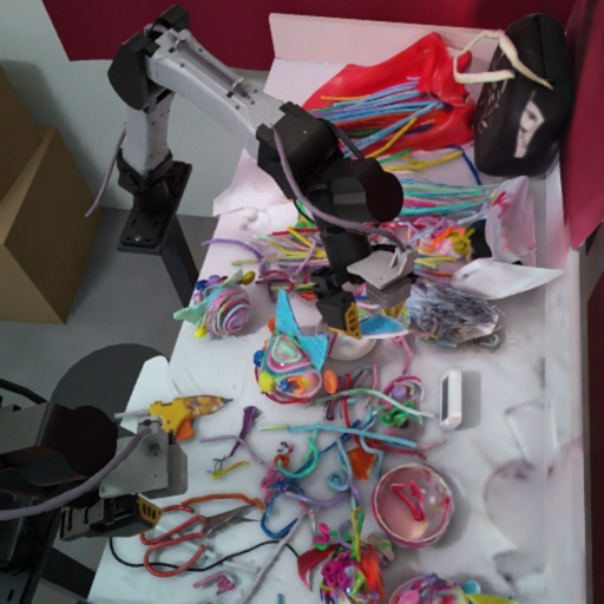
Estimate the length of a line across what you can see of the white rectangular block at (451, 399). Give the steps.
True size ≈ 8.9 cm
Edges: (451, 367), (451, 429)
Size in the image = 429 − 367 = 62 px
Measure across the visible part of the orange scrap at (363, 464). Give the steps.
True size ≈ 3.2 cm
Edges: (349, 460), (371, 467)
Size in the image = √((371 − 349)² + (467 − 460)²) = 23 px
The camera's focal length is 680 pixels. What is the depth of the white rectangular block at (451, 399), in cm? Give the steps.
Depth = focal length × true size ÷ size in the image = 680 × 8.9 ÷ 62 = 97.6 cm
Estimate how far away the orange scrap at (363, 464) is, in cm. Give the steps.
Depth = focal length × true size ÷ size in the image = 680 × 3.2 ÷ 23 = 94.6 cm
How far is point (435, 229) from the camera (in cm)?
110.2
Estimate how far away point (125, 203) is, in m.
2.228
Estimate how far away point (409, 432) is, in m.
0.960
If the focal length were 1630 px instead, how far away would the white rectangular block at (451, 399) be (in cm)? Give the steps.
Depth = focal length × true size ÷ size in the image = 1630 × 8.9 ÷ 62 = 234.0 cm
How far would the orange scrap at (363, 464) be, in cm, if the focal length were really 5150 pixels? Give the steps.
Depth = focal length × true size ÷ size in the image = 5150 × 3.2 ÷ 23 = 716.5 cm
